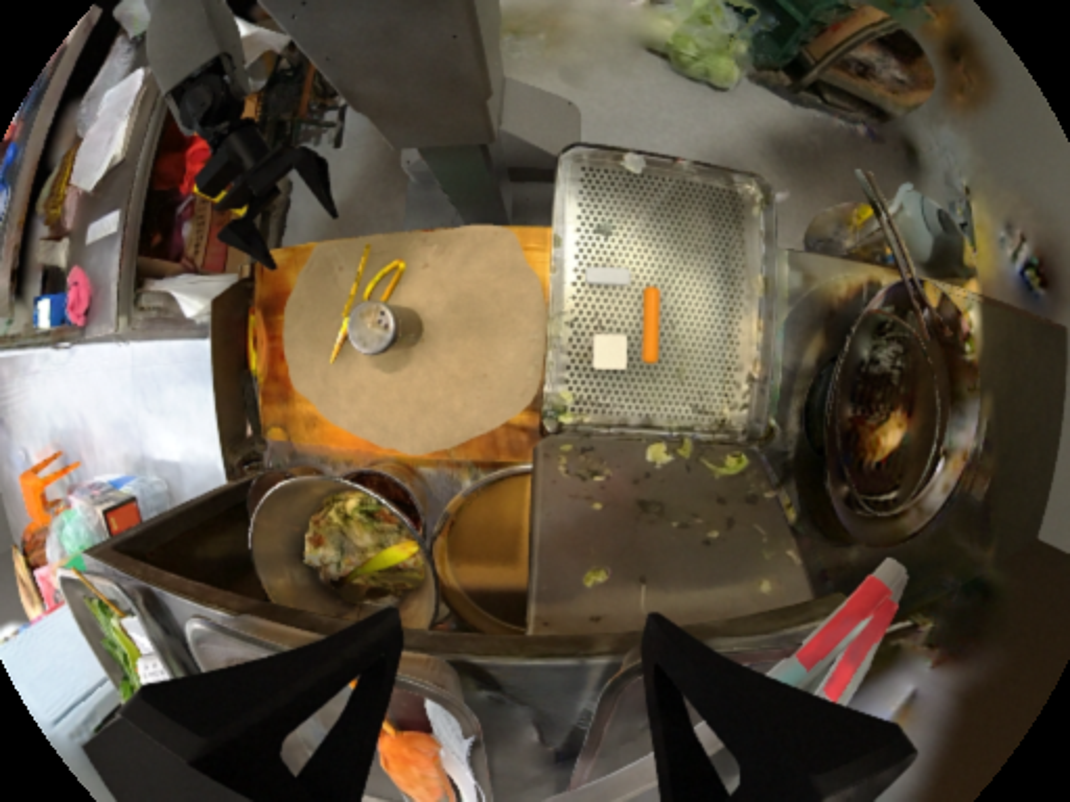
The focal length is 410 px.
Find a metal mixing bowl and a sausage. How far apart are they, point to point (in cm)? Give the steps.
Metal mixing bowl: pixel (287, 498), depth: about 47.4 cm
Sausage: pixel (655, 312), depth: about 48.9 cm
Offset in the image plane: about 54.3 cm
Depth offset = 48.9 - 47.4 = 1.5 cm
Distance = sqrt(offset in the image plane^2 + depth offset^2) = sqrt(54.3^2 + 1.5^2) = 54.3 cm
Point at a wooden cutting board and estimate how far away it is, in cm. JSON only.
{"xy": [270, 297], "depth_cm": 55.5}
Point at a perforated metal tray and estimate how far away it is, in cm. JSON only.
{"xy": [671, 214], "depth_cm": 48.7}
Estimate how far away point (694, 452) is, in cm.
48.2
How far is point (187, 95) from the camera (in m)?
0.235
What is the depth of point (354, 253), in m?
0.541
